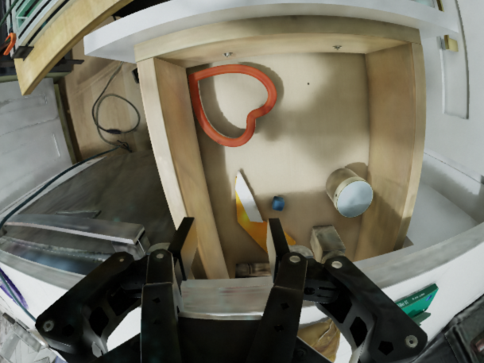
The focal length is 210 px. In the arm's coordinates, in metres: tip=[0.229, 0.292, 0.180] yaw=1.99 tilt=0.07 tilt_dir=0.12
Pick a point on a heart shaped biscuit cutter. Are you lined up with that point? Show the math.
Heart shaped biscuit cutter: at (234, 143)
Going straight down, the gripper lands at: (241, 153)
Gap right in the picture ≈ -0.006 m
Gap up in the picture ≈ 0.024 m
Picture right, in the arm's axes = (cos(yaw), sin(yaw)) = (cos(1.99), sin(1.99)) = (-0.407, 0.913)
Picture up, in the arm's axes = (-sin(yaw), cos(yaw)) = (-0.913, -0.407)
Move = gap right × picture right + gap up × picture up = -0.006 × (-0.407, 0.913) + 0.024 × (-0.913, -0.407) = (-0.019, -0.015) m
Target = tip + move = (0.229, 0.292) + (-0.019, -0.015) = (0.210, 0.277) m
Length of the move = √((-0.019)² + (-0.015)²) = 0.024 m
Lined up (within 0.02 m)? 0.024 ≥ 0.02, so no
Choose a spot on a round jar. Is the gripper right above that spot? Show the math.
Round jar: at (349, 199)
Going straight down, the gripper lands at: (241, 153)
Gap right in the picture ≈ 0.144 m
Gap up in the picture ≈ -0.042 m
Picture right, in the arm's axes = (cos(yaw), sin(yaw)) = (cos(1.99), sin(1.99)) = (-0.407, 0.913)
Picture up, in the arm's axes = (-sin(yaw), cos(yaw)) = (-0.913, -0.407)
Move = gap right × picture right + gap up × picture up = 0.144 × (-0.407, 0.913) + (-0.042) × (-0.913, -0.407) = (-0.020, 0.149) m
Target = tip + move = (0.229, 0.292) + (-0.020, 0.149) = (0.209, 0.441) m
Length of the move = √((-0.020)² + 0.149²) = 0.150 m
Lined up (within 0.02 m)? 0.150 ≥ 0.02, so no
